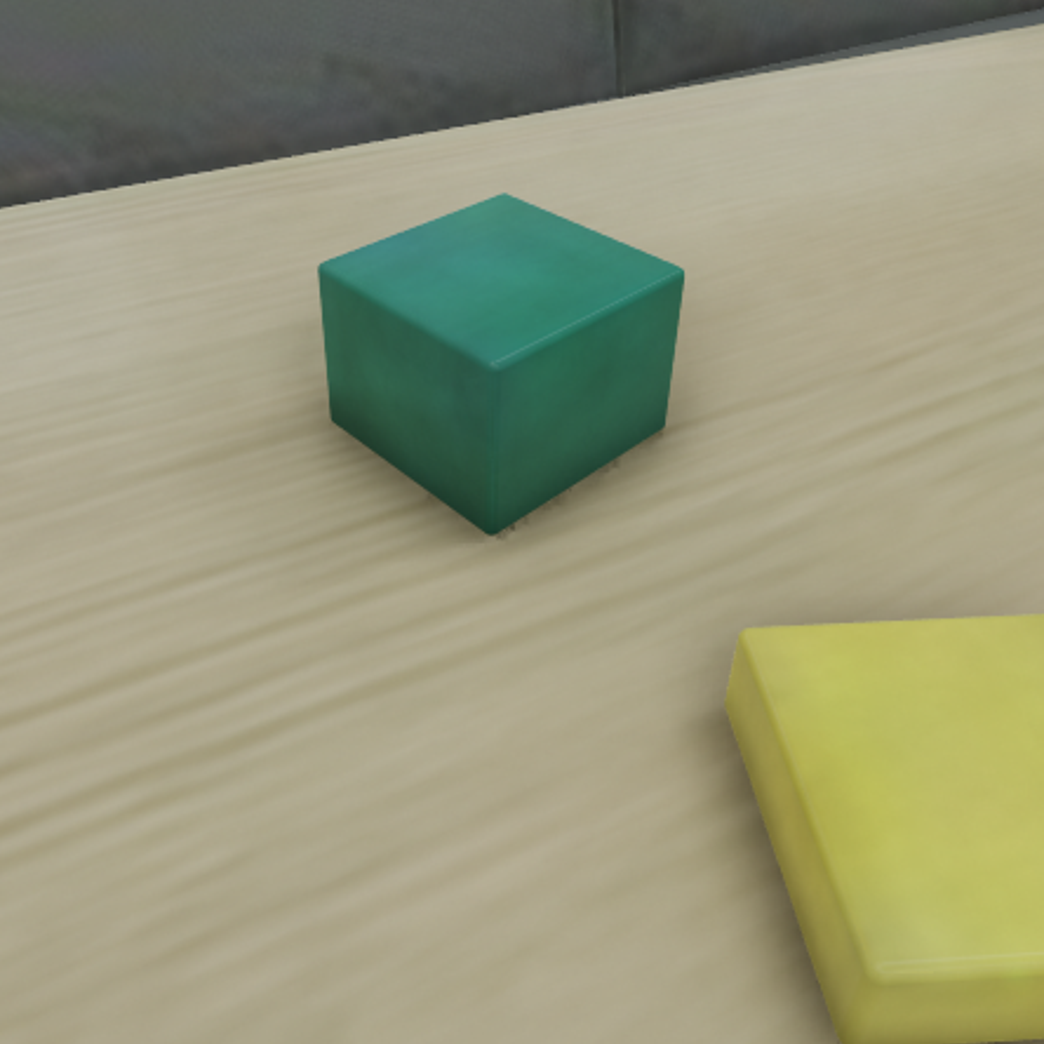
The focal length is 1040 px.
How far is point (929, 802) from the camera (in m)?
0.081
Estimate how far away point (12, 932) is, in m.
0.085
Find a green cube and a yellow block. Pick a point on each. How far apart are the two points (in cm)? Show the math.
Green cube: pixel (466, 384), depth ≈ 11.4 cm
Yellow block: pixel (929, 770), depth ≈ 8.4 cm
Difference in the image plane ≈ 4.8 cm
Depth difference = 11.4 - 8.4 = 3.0 cm
Straight-line distance = √(difference in the image plane² + depth difference²) = √(4.8² + 3.0²) = 5.7 cm
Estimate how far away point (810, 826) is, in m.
0.081
